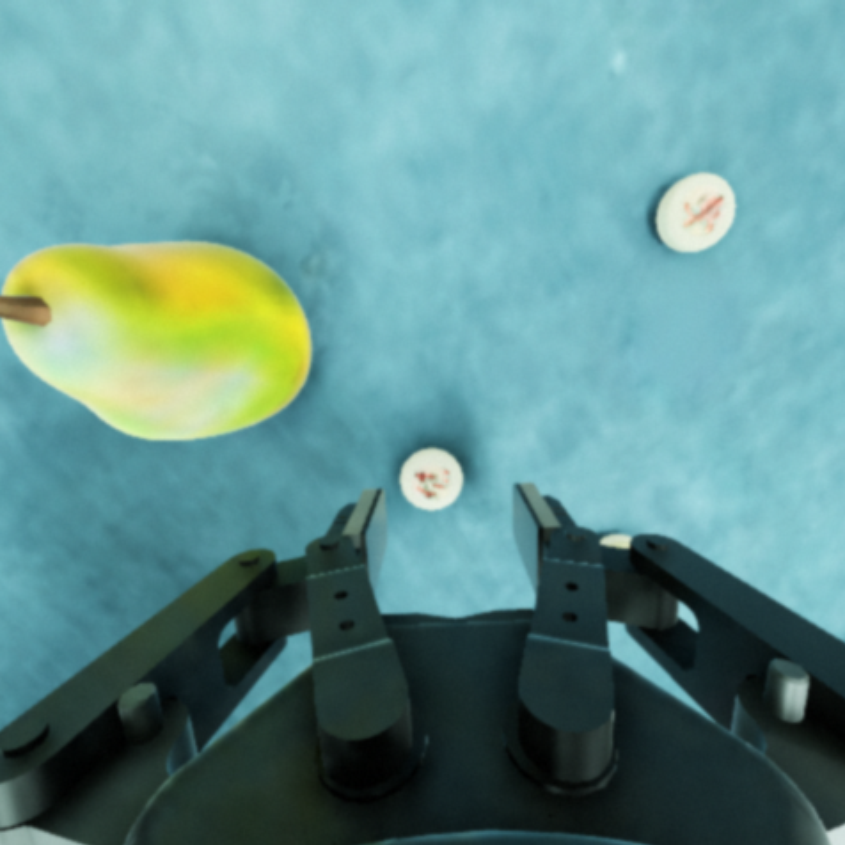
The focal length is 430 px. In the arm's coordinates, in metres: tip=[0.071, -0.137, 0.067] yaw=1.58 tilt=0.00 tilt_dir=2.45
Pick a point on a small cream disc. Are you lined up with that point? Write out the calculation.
Small cream disc: pixel (439, 476)
Where the gripper would land: (447, 485)
Offset right in the picture: about -0.003 m
Offset up in the picture: about 0.004 m
Picture right, in the arm's axes = (cos(yaw), sin(yaw)) = (cos(1.58), sin(1.58)) = (-0.009, 1.000)
Picture up, in the arm's axes = (-sin(yaw), cos(yaw)) = (-1.000, -0.009)
Move = offset right * picture right + offset up * picture up = -0.003 * (-0.009, 1.000) + 0.004 * (-1.000, -0.009) = (-0.004, -0.003) m
Target = tip + move = (0.071, -0.137) + (-0.004, -0.003) = (0.067, -0.140) m
Distance to move = sqrt((-0.004)^2 + (-0.003)^2) = 0.005 m
Lined up (within 0.02 m)? 0.005 < 0.02, so yes
